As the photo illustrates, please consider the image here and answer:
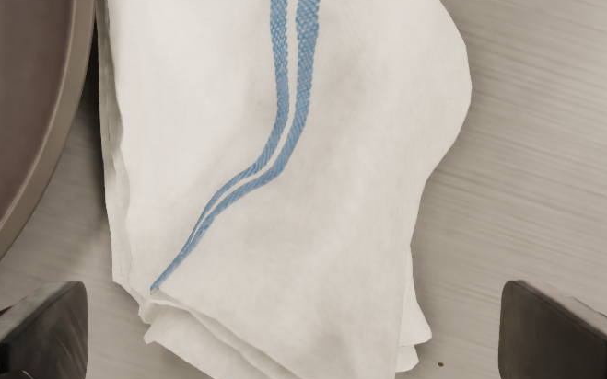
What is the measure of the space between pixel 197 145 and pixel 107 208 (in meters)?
0.050

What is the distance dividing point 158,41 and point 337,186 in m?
0.097

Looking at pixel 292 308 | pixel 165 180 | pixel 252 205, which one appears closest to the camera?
pixel 292 308

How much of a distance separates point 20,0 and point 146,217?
101 millimetres

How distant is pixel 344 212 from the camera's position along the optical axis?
16.3 centimetres

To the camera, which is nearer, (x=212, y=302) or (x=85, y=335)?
(x=85, y=335)

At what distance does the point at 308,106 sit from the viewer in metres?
0.205

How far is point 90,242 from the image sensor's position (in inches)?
9.99

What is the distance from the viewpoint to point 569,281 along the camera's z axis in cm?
26.6

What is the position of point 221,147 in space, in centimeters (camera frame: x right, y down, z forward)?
(-3.2, -1.6, 23.2)

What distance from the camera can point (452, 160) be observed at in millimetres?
257

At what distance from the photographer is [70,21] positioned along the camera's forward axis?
0.727 feet

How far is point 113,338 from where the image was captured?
259 millimetres

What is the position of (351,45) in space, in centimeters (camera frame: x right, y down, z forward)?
(1.5, -4.5, 19.3)

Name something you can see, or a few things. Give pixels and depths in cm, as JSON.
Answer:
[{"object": "white blue striped cloth", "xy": [279, 283], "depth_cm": 15.6}]

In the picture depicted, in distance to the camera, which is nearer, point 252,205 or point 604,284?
point 252,205

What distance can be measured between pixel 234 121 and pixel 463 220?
0.105m

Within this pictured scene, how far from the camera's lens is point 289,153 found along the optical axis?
0.664ft
